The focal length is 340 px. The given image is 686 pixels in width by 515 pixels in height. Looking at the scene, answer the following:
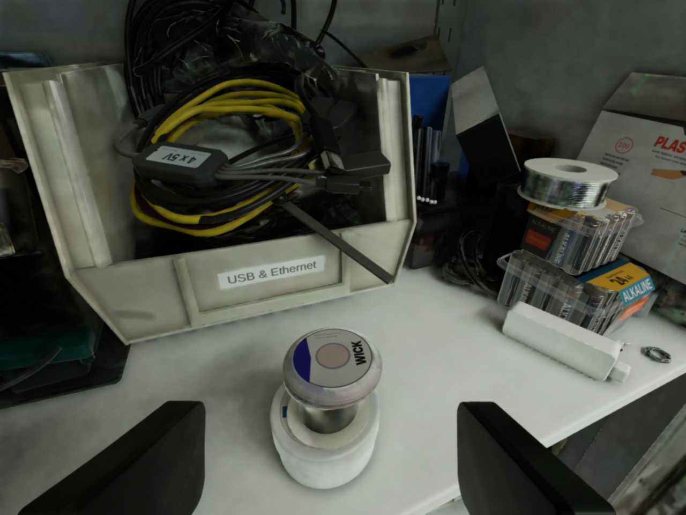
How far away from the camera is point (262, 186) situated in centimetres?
20.2

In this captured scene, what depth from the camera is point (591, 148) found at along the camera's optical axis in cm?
30.2

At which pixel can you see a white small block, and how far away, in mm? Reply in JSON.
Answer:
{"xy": [541, 326], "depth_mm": 246}

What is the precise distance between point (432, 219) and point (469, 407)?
0.265m

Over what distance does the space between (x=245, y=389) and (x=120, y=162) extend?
0.180 meters

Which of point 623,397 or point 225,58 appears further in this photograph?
point 225,58

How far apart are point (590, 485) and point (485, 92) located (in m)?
0.466

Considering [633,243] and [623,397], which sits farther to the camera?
[633,243]

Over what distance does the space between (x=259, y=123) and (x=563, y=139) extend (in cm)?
31.7

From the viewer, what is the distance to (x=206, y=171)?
197mm

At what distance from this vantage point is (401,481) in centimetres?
17.6

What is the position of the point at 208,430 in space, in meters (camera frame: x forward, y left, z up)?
(0.199, 0.078, -0.100)

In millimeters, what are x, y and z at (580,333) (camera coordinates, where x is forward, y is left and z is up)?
(236, -164, -53)

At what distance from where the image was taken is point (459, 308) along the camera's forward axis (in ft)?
0.979

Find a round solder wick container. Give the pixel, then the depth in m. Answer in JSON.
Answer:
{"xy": [330, 353], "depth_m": 0.152}

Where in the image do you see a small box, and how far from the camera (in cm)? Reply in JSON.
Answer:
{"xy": [485, 116], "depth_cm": 29.8}

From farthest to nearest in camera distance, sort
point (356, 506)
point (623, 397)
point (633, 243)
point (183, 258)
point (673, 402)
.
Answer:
point (673, 402) > point (633, 243) > point (623, 397) > point (183, 258) > point (356, 506)

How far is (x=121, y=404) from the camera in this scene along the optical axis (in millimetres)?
213

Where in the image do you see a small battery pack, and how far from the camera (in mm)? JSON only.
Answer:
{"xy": [576, 250], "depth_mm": 239}

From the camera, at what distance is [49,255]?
0.640ft

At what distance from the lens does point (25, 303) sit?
0.654 ft

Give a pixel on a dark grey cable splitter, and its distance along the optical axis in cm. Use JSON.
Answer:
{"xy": [200, 168], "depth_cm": 19.9}
